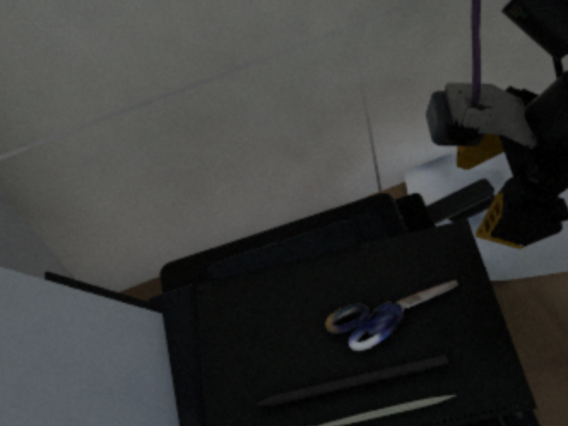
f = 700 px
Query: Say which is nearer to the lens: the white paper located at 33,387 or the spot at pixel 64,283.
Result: The white paper located at 33,387.
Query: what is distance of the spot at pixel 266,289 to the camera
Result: 72.7 centimetres.
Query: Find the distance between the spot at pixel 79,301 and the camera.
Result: 66.7 centimetres.
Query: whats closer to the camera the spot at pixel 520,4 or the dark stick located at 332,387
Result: The spot at pixel 520,4.
